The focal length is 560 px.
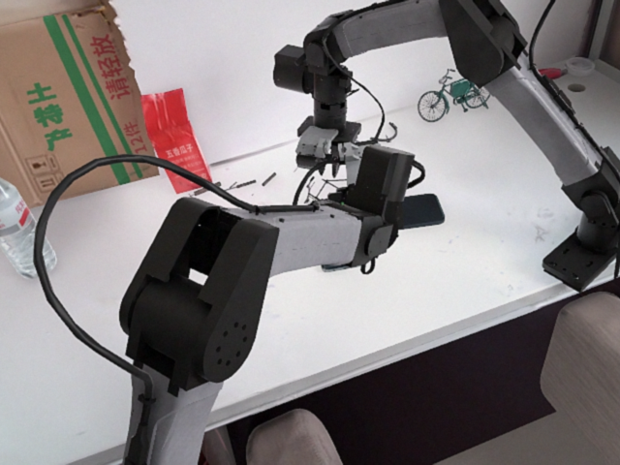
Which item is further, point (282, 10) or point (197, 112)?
point (197, 112)

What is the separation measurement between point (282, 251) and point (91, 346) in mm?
185

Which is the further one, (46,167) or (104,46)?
(46,167)

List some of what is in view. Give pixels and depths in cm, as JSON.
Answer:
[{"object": "green model bicycle", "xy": [459, 92], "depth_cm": 119.9}, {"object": "translucent whitish ring", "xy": [578, 66], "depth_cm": 132.7}]

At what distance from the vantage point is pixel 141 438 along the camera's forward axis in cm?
43.1

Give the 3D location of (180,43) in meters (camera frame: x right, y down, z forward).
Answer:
(-0.233, -0.342, 1.012)

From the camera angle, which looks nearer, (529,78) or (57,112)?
(529,78)

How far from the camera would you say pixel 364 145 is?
77.4 cm

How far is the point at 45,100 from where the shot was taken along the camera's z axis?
104.6cm

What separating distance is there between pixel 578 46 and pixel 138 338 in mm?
1297

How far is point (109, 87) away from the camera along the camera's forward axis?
42.13 inches

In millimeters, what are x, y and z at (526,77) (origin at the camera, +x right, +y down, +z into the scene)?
(291, -209, 752)

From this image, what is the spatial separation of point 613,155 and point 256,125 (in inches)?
26.46

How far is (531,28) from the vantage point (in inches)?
49.33

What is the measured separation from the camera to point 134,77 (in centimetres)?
107.3

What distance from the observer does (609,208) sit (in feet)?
2.60

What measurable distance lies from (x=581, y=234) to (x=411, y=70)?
53.5cm

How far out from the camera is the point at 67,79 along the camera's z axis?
3.406 ft
